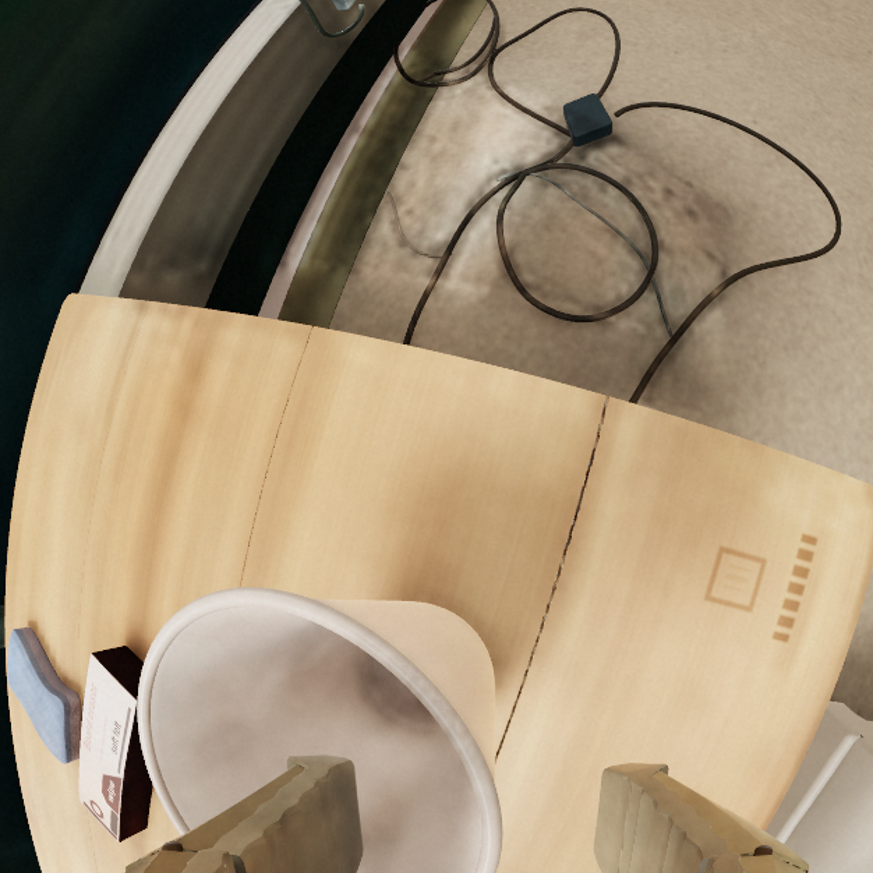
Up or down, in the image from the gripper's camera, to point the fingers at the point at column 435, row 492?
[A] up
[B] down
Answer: [A] up
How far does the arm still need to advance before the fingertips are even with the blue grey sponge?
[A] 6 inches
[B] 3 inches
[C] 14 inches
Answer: [A] 6 inches
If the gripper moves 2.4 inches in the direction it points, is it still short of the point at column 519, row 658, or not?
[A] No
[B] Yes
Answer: [B] Yes
